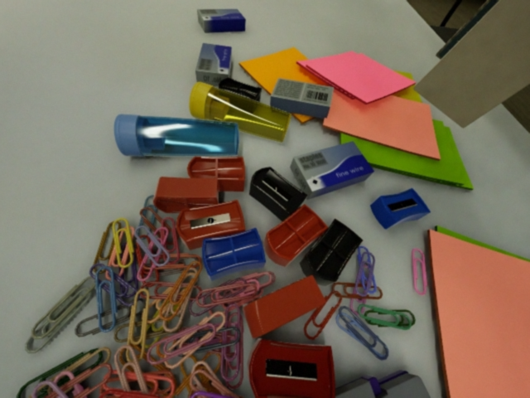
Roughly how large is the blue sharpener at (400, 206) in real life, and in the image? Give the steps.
Physical size: about 3.4 cm
Edges: (374, 215), (422, 200)
Apparent size = sqrt((422 - 374)^2 + (215 - 200)^2) = 50 px
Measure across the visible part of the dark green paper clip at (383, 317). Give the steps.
Physical size: about 2.9 cm
Edges: (357, 311), (410, 323)
Apparent size = sqrt((410 - 357)^2 + (323 - 311)^2) = 54 px
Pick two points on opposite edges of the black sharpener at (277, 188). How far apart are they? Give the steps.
Physical size: about 2.2 cm
Edges: (265, 206), (285, 179)
Apparent size = sqrt((285 - 265)^2 + (206 - 179)^2) = 34 px
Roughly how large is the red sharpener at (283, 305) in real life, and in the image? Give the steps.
Physical size: about 3.6 cm
Edges: (247, 323), (319, 289)
Apparent size = sqrt((319 - 247)^2 + (323 - 289)^2) = 80 px
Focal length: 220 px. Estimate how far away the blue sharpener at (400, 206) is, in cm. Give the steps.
Depth = focal length * physical size / apparent size = 220 * 3.4 / 50 = 15.0 cm
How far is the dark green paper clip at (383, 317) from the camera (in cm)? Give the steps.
Depth = focal length * physical size / apparent size = 220 * 2.9 / 54 = 11.8 cm
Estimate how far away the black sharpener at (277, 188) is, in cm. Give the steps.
Depth = focal length * physical size / apparent size = 220 * 2.2 / 34 = 14.2 cm
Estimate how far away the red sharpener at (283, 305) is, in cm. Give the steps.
Depth = focal length * physical size / apparent size = 220 * 3.6 / 80 = 9.9 cm
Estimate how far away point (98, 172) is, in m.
0.142
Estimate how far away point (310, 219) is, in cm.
12.9
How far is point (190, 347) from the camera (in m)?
0.092
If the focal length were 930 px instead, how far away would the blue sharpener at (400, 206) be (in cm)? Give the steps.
Depth = focal length * physical size / apparent size = 930 * 3.4 / 50 = 63.2 cm
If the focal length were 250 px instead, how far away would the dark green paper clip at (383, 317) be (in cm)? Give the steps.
Depth = focal length * physical size / apparent size = 250 * 2.9 / 54 = 13.4 cm
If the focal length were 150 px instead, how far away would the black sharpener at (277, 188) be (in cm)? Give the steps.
Depth = focal length * physical size / apparent size = 150 * 2.2 / 34 = 9.7 cm
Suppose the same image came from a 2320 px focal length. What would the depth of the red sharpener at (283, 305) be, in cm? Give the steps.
Depth = focal length * physical size / apparent size = 2320 * 3.6 / 80 = 104.4 cm
